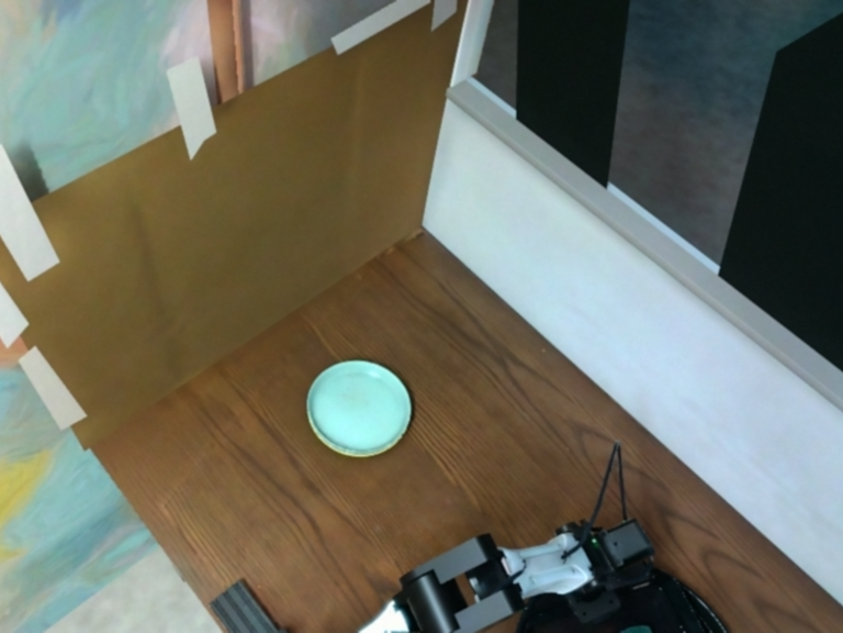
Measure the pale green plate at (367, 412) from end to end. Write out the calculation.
Physical size: about 18.5 cm
Endpoints: (307, 407), (410, 407)
Size in the image = 410 - 307 = 103 px
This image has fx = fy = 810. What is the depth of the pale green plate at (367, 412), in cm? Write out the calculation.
Distance = focal length * physical size / size in the image = 810 * 18.5 / 103 = 145.5 cm
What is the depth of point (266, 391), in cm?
148.8
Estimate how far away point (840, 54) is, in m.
0.899
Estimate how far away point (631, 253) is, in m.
1.270
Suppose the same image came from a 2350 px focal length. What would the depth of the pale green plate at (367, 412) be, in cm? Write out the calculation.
Distance = focal length * physical size / size in the image = 2350 * 18.5 / 103 = 422.1 cm
